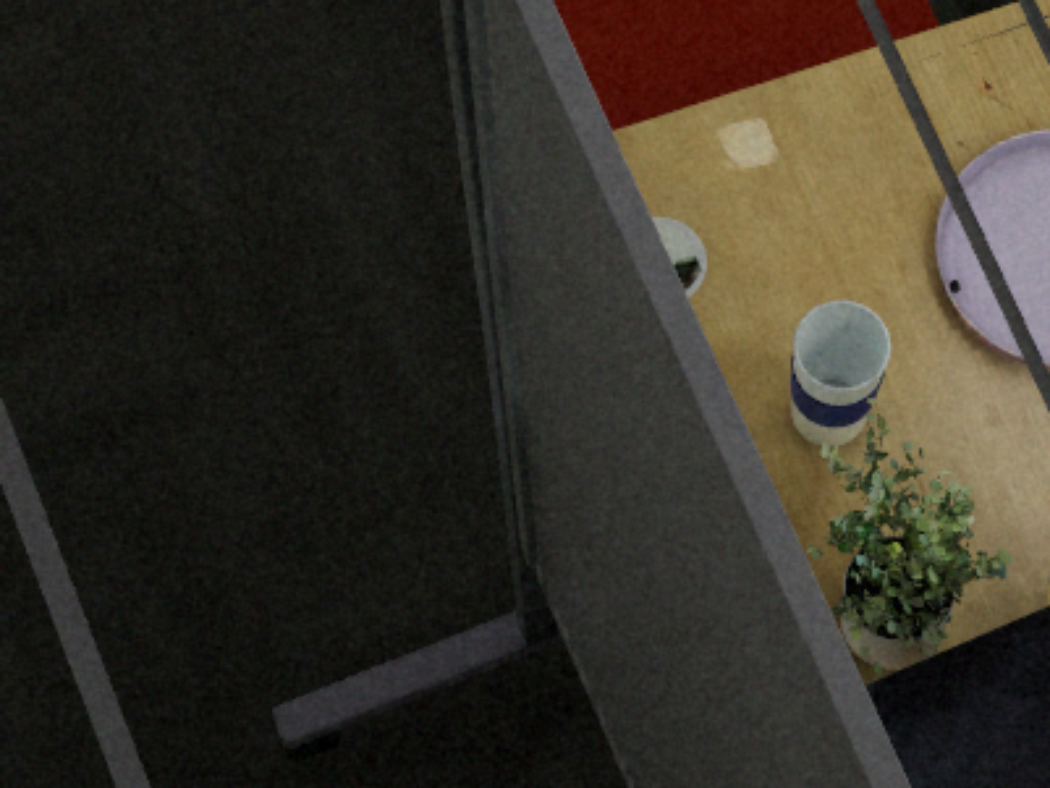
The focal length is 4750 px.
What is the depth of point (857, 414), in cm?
432.0
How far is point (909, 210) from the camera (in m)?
4.50
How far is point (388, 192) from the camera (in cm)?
535.2
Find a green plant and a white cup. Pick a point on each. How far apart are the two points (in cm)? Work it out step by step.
Green plant: at (886, 632), depth ≈ 423.2 cm
White cup: at (833, 352), depth ≈ 436.7 cm
Gap across the image ≈ 25.3 cm
Depth gap = 436.7 − 423.2 = 13.5 cm
Total distance = √(gap across the image² + depth gap²) = √(25.3² + 13.5²) = 28.7 cm
